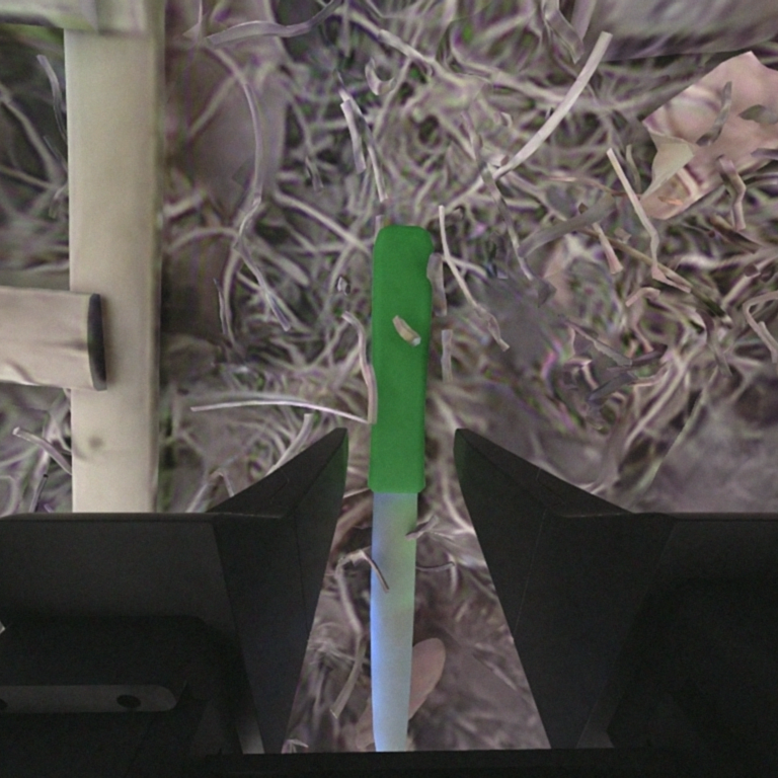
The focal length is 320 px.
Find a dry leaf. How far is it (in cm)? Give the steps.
Pixel: (680, 178)
Edge pixels: (686, 89), (747, 174)
Size in pixels = √((747 − 686)² + (174 − 89)²) = 105 px
True size ≈ 4.0 cm
Distance = focal length × true size ÷ size in pixels = 320 × 4.0 ÷ 105 = 12.2 cm
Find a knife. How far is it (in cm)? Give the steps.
Pixel: (393, 647)
Edge pixels: (369, 487), (423, 489)
Size in pixels = √((423 − 369)² + (489 − 487)²) = 54 px
True size ≈ 2.1 cm
Distance = focal length × true size ÷ size in pixels = 320 × 2.1 ÷ 54 = 12.4 cm
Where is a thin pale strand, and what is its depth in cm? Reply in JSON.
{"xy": [234, 402], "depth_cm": 12.8}
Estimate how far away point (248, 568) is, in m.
0.04
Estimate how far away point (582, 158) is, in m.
0.14
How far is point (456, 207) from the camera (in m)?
0.14
